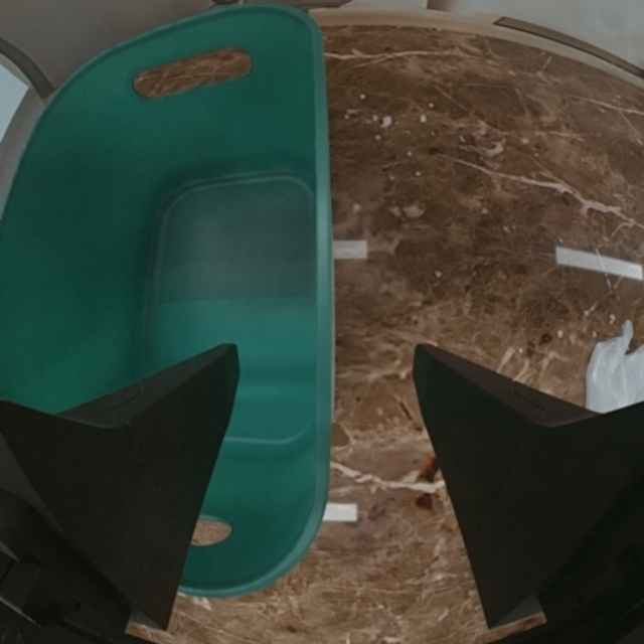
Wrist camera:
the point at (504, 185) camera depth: 23.2cm
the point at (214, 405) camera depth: 7.4cm
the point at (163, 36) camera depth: 11.6cm
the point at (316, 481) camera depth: 7.6cm
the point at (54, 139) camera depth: 12.9cm
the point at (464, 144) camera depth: 24.0cm
